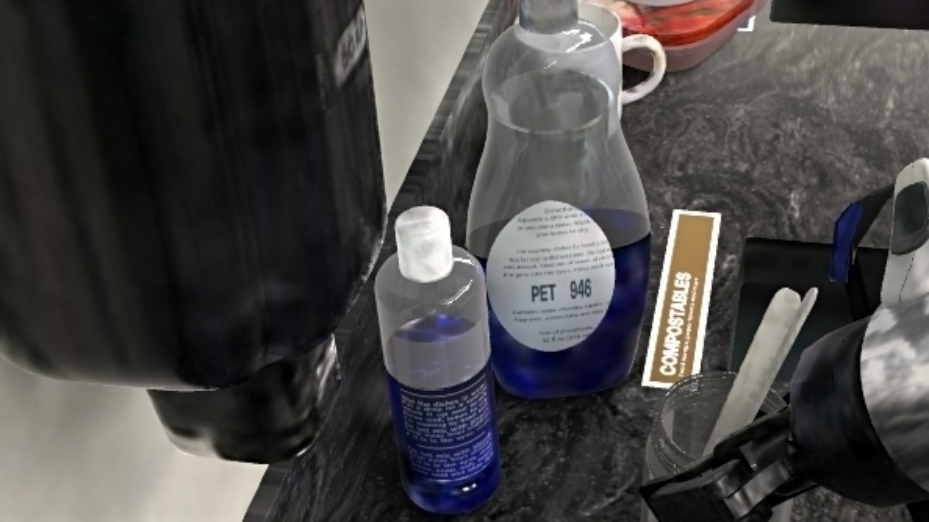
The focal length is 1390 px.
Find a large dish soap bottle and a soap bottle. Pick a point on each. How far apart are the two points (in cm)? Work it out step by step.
Large dish soap bottle: pixel (581, 188), depth ≈ 75.1 cm
Soap bottle: pixel (462, 408), depth ≈ 72.1 cm
Gap across the image ≈ 13.0 cm
Depth gap = 75.1 - 72.1 = 3.0 cm
Straight-line distance = √(gap across the image² + depth gap²) = √(13.0² + 3.0²) = 13.3 cm
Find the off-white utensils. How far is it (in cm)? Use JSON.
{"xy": [760, 349], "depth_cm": 68.4}
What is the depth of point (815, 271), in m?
0.957
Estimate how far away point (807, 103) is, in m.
1.088
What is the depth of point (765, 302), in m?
1.125
